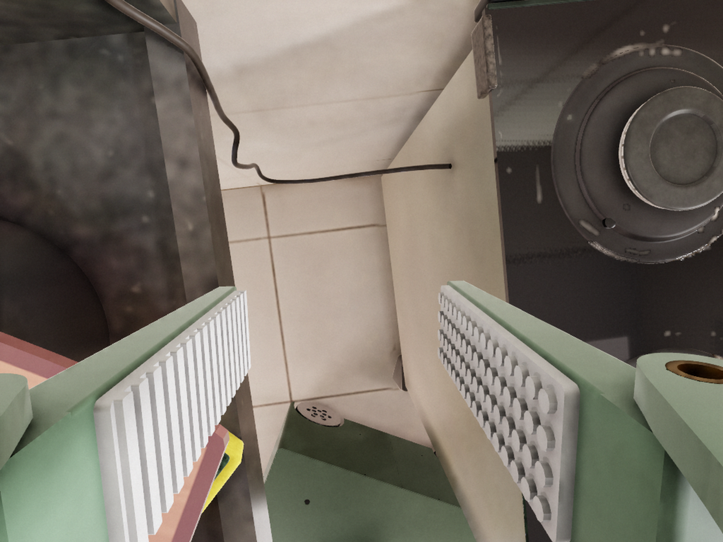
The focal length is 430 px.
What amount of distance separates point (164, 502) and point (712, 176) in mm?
368

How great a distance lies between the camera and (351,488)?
928 millimetres

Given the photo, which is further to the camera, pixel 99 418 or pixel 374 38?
pixel 374 38

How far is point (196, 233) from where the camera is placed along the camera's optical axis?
284 mm

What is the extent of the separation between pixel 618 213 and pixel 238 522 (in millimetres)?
350

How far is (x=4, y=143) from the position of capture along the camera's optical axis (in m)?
0.28

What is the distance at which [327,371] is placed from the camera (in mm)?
1229

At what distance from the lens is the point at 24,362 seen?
0.560ft

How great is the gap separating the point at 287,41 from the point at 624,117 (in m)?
0.27

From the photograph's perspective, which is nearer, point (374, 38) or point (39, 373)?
point (39, 373)

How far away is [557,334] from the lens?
0.229ft

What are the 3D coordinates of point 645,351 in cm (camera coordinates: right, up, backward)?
(21.9, -6.2, -33.0)

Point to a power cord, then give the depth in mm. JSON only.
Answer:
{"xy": [158, 29], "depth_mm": 246}

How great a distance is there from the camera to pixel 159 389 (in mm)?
61

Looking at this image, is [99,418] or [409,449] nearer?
[99,418]

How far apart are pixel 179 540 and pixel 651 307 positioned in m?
0.34

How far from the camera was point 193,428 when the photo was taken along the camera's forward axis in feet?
0.24

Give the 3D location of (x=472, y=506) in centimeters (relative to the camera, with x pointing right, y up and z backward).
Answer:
(14.3, -30.3, -55.3)
